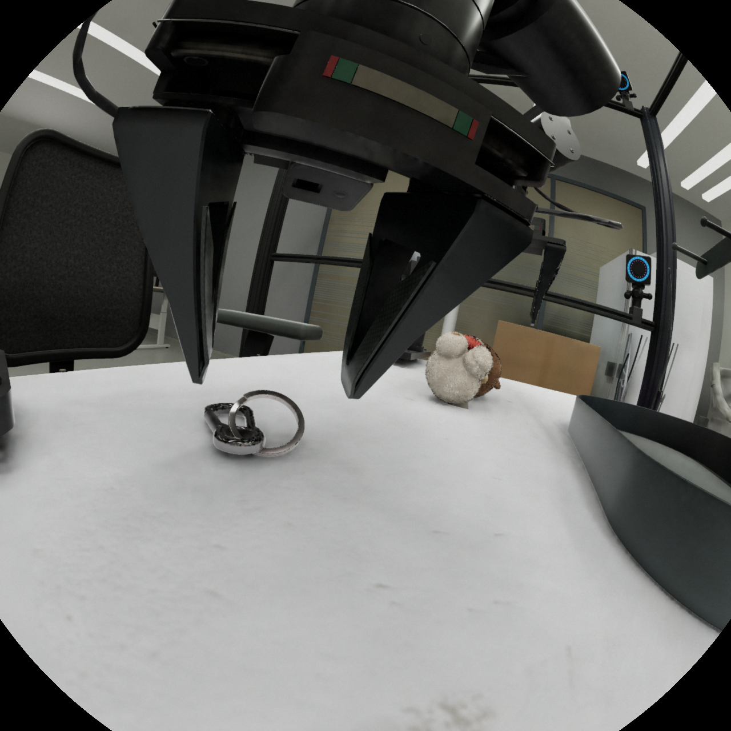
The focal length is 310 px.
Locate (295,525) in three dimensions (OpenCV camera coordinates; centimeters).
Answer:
(-1.7, 4.0, 6.8)

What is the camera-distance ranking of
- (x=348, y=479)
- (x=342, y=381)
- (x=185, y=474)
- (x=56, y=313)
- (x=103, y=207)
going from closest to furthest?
(x=185, y=474), (x=348, y=479), (x=342, y=381), (x=56, y=313), (x=103, y=207)

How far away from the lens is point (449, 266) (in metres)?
0.071

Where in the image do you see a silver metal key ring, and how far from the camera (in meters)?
[233,429], 0.100 meters

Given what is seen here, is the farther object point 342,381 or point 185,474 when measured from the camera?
point 342,381

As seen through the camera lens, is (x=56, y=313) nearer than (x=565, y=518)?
No

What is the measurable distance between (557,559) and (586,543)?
0.68 inches

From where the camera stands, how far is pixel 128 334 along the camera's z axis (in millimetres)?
625

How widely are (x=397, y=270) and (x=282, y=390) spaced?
0.381ft

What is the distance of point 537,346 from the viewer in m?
1.730

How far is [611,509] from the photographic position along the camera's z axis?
79 mm

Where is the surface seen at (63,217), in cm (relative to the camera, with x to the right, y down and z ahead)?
(-69.1, -33.8, 39.3)

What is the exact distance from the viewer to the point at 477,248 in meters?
0.067

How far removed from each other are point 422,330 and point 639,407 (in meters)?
0.305

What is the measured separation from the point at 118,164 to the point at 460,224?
918 mm

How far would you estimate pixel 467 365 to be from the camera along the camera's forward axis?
0.225m

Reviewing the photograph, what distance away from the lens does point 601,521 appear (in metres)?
0.080

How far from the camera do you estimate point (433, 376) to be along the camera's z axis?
0.782ft
